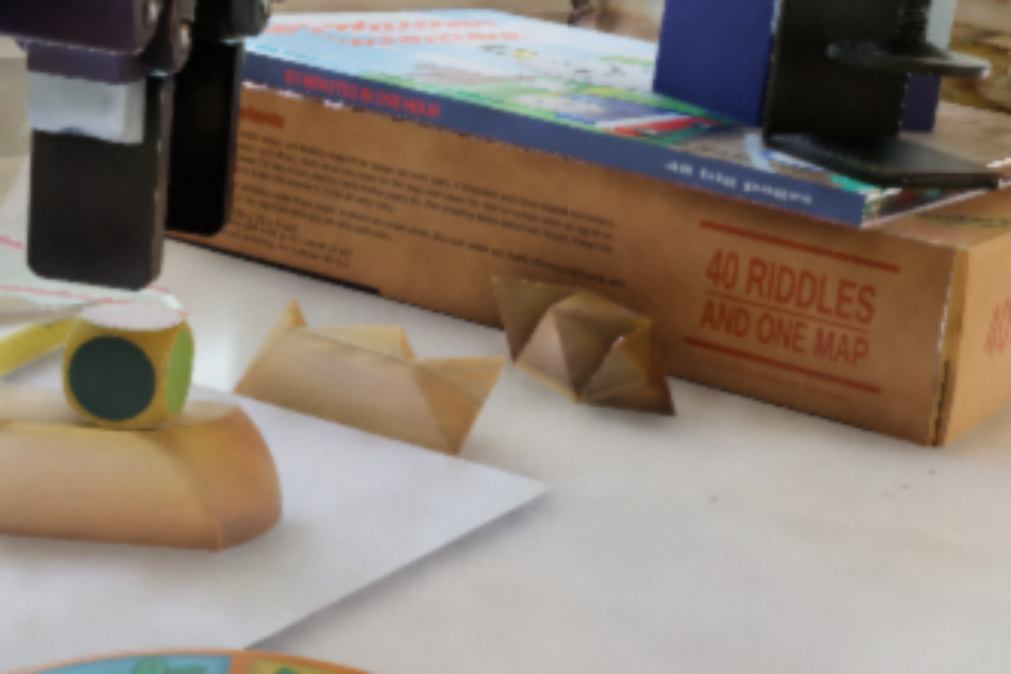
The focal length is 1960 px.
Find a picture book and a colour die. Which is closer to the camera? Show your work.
Picture book: pixel (551, 74), depth: about 62.2 cm
Colour die: pixel (122, 371), depth: about 36.0 cm
Compare the depths: 36.0 < 62.2
Closer to the camera: colour die
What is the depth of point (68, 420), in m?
0.364
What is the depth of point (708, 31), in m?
0.591
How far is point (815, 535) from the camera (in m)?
0.431
